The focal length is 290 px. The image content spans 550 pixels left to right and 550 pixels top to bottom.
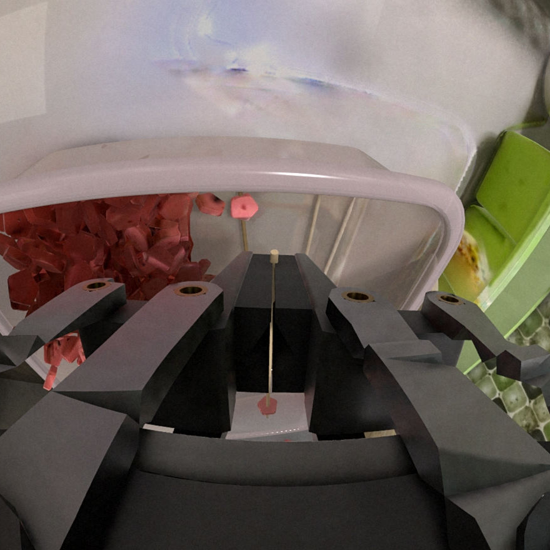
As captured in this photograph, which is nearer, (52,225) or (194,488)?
(194,488)

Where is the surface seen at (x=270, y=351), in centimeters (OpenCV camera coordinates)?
(-0.2, 3.8, 13.9)

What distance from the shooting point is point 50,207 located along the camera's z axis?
9.6cm

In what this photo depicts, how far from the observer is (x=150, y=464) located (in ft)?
0.064

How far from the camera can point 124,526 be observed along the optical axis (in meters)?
0.013

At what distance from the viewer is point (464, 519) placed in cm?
1.0

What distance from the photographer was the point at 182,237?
0.143m

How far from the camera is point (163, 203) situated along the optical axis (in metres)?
0.123

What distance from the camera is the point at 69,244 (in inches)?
3.95

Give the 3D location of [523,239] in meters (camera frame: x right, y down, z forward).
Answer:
(0.152, -0.024, 0.129)

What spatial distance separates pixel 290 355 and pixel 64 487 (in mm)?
53

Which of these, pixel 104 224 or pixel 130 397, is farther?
pixel 104 224

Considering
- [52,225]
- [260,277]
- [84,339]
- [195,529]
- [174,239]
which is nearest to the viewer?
[195,529]

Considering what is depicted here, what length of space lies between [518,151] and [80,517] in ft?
0.784

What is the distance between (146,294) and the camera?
151 mm

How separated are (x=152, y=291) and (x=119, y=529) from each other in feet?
0.500

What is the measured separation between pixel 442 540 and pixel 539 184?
0.671 ft

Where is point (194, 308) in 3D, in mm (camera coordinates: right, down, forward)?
(-12, 5, 40)

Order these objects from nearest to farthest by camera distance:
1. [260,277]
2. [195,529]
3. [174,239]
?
1. [195,529]
2. [260,277]
3. [174,239]

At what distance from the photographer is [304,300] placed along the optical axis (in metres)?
0.062

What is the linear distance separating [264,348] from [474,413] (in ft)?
0.189

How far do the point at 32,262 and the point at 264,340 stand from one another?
108 mm
